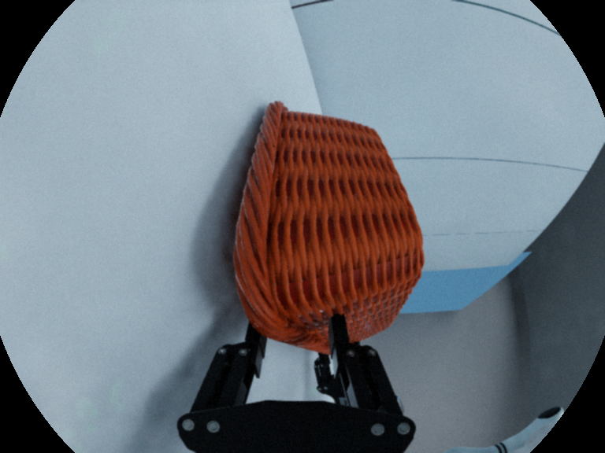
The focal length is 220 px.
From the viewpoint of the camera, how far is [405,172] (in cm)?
56.9

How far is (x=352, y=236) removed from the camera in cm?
10.0

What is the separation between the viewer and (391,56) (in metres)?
0.317

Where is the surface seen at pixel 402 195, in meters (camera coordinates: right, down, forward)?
(0.060, -0.018, 0.122)

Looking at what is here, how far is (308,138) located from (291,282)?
104 mm

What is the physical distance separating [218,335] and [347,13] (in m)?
0.490

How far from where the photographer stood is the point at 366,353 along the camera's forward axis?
0.090m

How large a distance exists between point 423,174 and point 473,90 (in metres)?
0.286

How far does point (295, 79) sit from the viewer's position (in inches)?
10.82

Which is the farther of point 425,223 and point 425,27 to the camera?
point 425,223

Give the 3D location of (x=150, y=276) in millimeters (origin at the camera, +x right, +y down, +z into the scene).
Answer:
(-65, 22, 78)

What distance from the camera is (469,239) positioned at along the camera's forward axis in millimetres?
785

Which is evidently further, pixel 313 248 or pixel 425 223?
pixel 425 223

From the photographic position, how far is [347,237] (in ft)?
0.329

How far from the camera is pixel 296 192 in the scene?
0.113 metres

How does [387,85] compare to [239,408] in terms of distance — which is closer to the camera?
[239,408]

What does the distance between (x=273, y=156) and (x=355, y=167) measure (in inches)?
1.97
